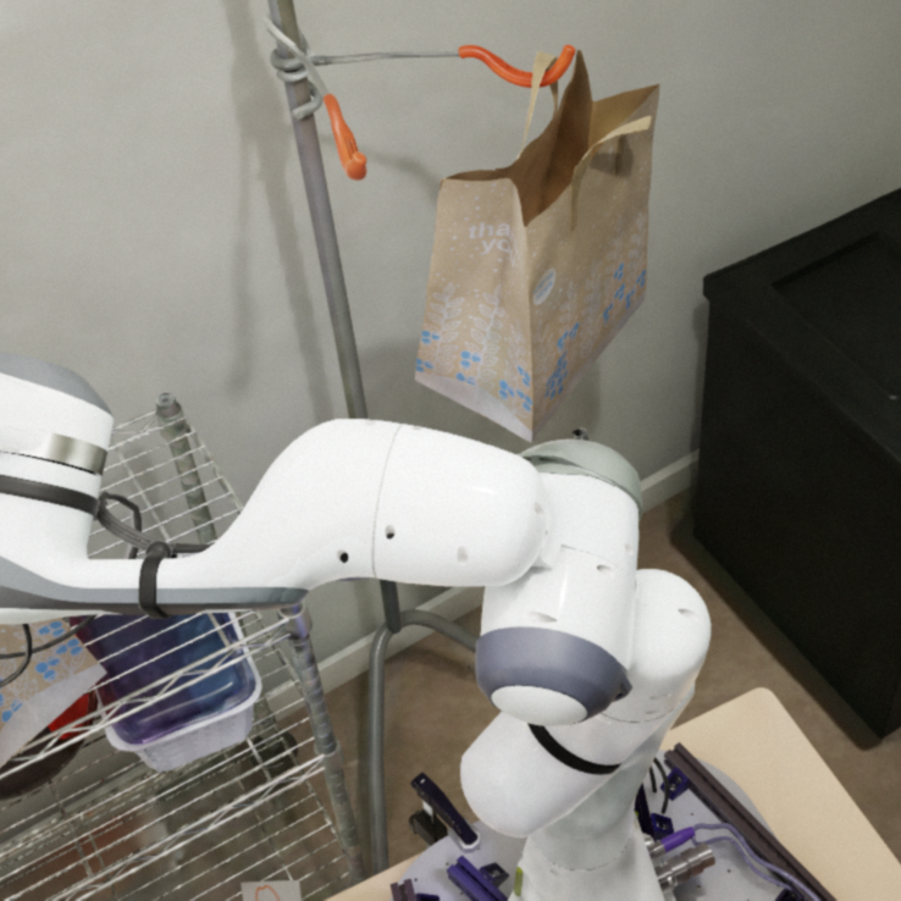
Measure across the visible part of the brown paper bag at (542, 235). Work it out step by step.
Real span ≈ 40.6 cm
Opposite edges: (517, 434), (559, 105)
Span in pixels = sqrt((559 - 517)^2 + (434 - 105)^2) = 332 px
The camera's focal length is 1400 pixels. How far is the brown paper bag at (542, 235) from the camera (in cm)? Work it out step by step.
Distance = focal length * real span / span in pixels = 1400 * 40.6 / 332 = 171.2 cm
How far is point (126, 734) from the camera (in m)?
1.70
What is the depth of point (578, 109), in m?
1.68
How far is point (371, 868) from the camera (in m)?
2.42
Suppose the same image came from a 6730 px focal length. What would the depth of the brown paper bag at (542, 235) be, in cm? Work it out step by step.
Distance = focal length * real span / span in pixels = 6730 * 40.6 / 332 = 823.0 cm
